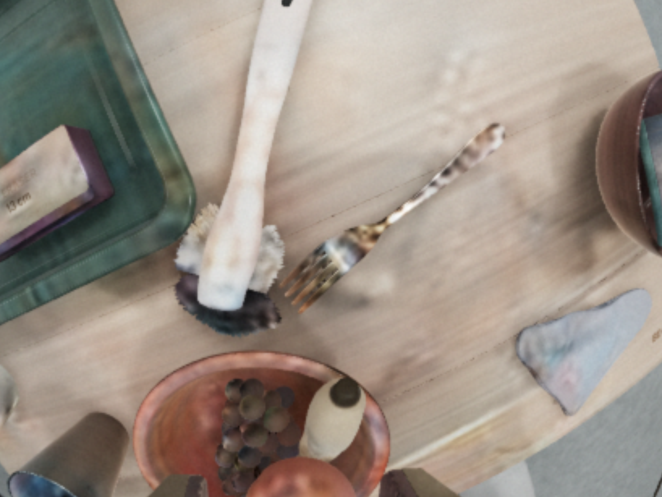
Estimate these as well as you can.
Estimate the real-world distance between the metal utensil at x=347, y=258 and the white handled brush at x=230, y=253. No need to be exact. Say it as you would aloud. eight centimetres
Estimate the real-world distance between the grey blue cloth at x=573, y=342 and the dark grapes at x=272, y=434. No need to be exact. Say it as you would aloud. twenty-six centimetres
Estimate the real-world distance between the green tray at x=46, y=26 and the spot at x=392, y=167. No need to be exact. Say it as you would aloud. twenty-eight centimetres
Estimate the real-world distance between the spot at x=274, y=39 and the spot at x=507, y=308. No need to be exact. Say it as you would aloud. twenty-six centimetres
